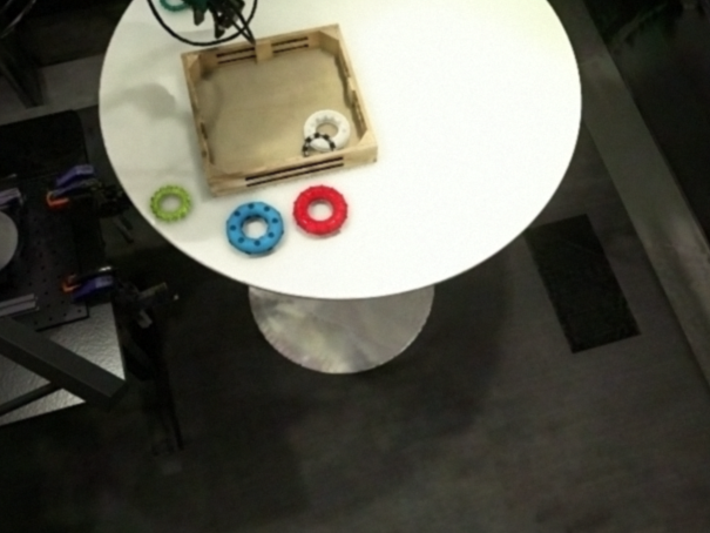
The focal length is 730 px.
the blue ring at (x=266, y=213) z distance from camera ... 4.1 ft
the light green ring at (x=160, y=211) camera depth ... 4.1 ft
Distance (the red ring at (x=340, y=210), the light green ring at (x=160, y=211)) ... 1.0 ft
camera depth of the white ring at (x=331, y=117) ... 4.4 ft
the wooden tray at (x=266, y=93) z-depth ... 4.5 ft
